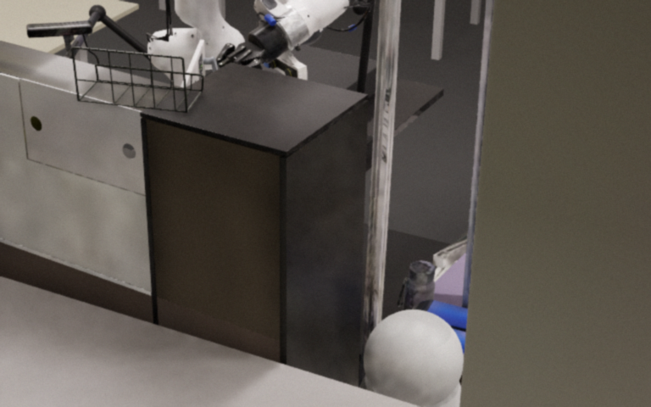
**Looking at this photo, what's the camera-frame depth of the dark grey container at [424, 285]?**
approx. 318 centimetres

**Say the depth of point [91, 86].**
approx. 220 centimetres

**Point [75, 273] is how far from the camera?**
approx. 239 centimetres

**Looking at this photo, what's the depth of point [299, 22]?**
approx. 249 centimetres

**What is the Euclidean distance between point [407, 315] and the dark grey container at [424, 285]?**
approx. 91 centimetres

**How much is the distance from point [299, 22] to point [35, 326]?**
approx. 81 centimetres

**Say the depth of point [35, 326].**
approx. 226 centimetres

